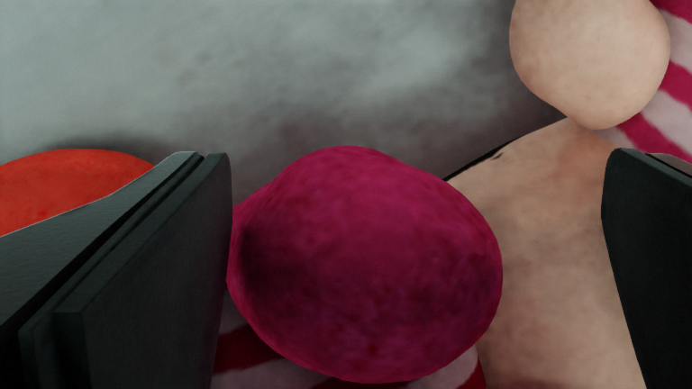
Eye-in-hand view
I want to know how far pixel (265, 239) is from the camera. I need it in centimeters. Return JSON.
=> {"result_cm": 10.2}
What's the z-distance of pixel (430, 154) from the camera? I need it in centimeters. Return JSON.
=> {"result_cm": 21.0}
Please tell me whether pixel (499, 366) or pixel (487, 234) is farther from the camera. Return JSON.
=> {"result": "pixel (499, 366)"}
